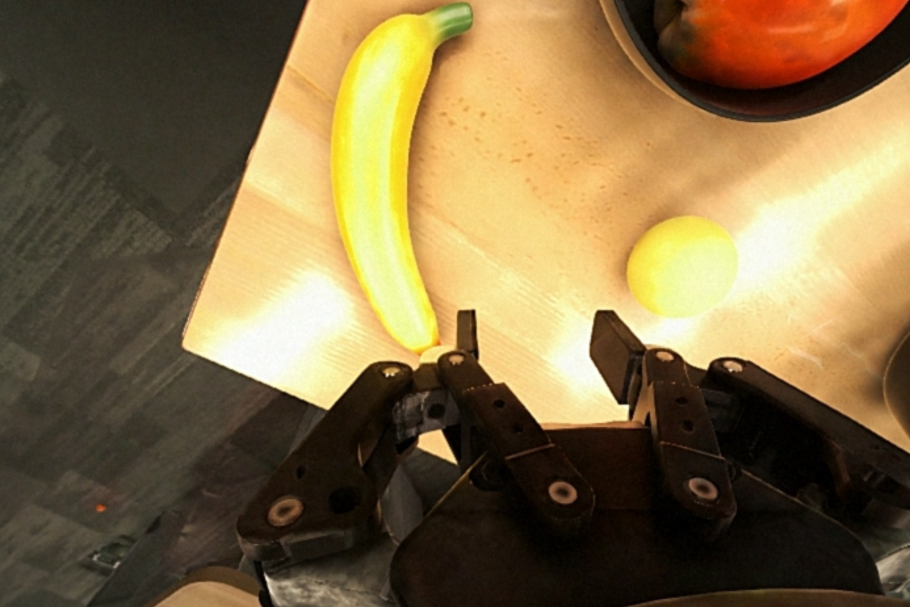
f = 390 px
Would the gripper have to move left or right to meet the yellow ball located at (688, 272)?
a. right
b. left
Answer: a
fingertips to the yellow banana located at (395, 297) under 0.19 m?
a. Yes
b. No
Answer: a
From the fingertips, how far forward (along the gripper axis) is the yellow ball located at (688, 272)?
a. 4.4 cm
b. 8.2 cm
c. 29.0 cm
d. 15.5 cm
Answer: a
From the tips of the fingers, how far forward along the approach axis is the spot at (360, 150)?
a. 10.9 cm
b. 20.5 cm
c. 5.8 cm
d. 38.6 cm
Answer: c
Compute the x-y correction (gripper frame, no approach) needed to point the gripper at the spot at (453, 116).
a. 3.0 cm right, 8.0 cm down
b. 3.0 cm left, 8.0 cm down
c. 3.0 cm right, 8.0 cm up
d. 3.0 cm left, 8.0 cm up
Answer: d
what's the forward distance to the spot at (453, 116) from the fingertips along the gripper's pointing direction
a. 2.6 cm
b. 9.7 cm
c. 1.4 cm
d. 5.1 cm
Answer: b
